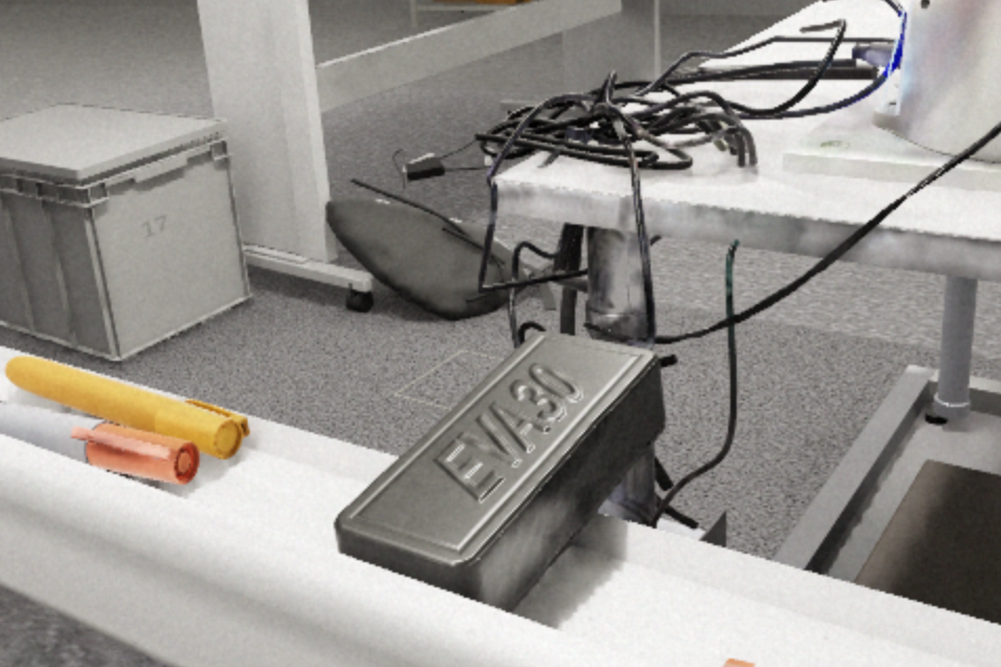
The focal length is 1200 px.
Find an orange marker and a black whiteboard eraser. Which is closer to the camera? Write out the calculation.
Orange marker: pixel (87, 395), depth: about 49.2 cm
Black whiteboard eraser: pixel (580, 401), depth: about 38.5 cm
Comparison: 38.5 < 49.2
Answer: black whiteboard eraser
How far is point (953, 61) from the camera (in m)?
0.724
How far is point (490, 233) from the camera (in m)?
0.833
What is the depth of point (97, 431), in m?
0.450
